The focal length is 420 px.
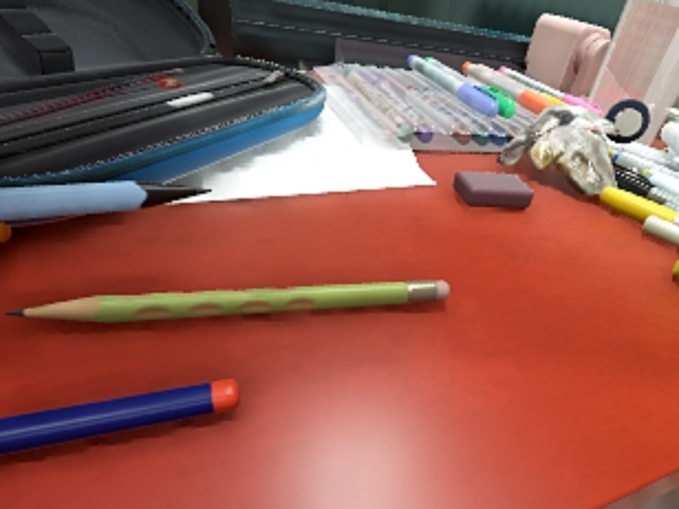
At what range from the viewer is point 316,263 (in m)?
0.16

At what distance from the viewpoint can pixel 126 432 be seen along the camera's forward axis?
0.10m

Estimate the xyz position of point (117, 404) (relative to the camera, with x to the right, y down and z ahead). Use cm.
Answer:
(-4.7, 3.4, 9.9)

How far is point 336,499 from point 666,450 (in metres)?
0.09

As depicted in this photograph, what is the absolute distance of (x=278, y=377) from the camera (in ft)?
0.38

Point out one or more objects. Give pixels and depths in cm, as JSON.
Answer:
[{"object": "green pencil", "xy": [248, 300], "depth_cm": 13.2}, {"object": "crumpled wrapper", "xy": [554, 144], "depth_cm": 25.6}, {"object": "light blue writing utensil", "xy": [69, 201], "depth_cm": 12.4}, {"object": "blue pencil", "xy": [166, 406], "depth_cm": 10.0}]

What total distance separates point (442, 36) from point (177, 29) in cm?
23.7

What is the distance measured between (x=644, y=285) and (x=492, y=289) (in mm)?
79

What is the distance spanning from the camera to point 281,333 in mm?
131

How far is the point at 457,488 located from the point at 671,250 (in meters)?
0.20

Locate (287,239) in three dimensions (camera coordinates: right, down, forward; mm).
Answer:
(-18, -5, 176)

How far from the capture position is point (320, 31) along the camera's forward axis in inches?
15.61

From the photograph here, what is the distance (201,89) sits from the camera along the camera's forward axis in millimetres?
261

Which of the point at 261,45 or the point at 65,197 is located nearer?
the point at 65,197

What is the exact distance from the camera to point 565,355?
0.13 metres

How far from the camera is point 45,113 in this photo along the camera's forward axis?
214 millimetres

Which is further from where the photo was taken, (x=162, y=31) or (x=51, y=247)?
(x=162, y=31)

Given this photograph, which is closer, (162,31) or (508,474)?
(508,474)
